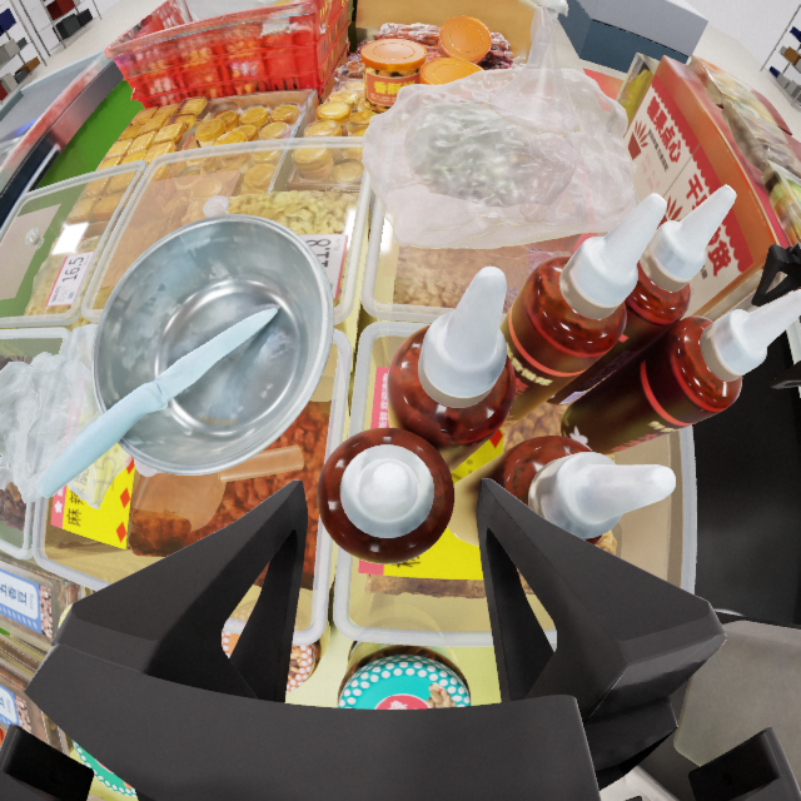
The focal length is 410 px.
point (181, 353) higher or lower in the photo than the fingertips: Higher.
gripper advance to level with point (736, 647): 1.8 cm.
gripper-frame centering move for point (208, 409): Left 14.8 cm, down 6.6 cm.
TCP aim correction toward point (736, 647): Right 34.2 cm, down 26.0 cm.
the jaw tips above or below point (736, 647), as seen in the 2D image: Above.
